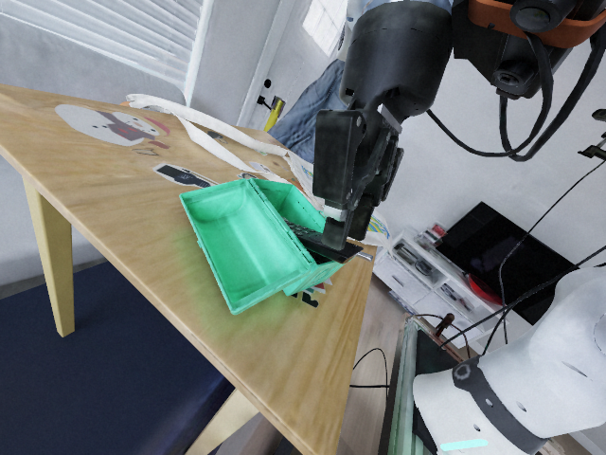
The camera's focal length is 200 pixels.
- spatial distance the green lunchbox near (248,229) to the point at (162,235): 3.3 inches
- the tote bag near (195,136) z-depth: 14.7 inches
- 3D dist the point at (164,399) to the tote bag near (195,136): 23.6 inches
